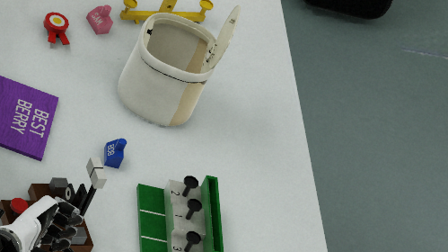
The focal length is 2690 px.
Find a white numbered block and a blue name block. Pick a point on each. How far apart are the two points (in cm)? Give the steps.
White numbered block: at (180, 210), depth ≈ 414.9 cm
Blue name block: at (114, 146), depth ≈ 423.0 cm
Offset in the image plane ≈ 14.2 cm
Depth offset = 423.0 - 414.9 = 8.1 cm
Total distance = √(offset in the image plane² + depth offset²) = √(14.2² + 8.1²) = 16.3 cm
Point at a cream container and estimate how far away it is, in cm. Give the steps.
Location: (182, 55)
Opposite edges: (139, 35), (213, 72)
Apparent size = √((213 - 139)² + (72 - 35)²) = 83 px
Physical size ≈ 13.2 cm
Depth = focal length · physical size / apparent size = 2690 · 13.2 / 83 = 427.8 cm
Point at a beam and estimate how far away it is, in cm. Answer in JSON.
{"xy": [191, 15], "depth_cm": 453.5}
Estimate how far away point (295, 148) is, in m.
4.413
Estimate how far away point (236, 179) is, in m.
4.309
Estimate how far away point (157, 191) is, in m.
4.209
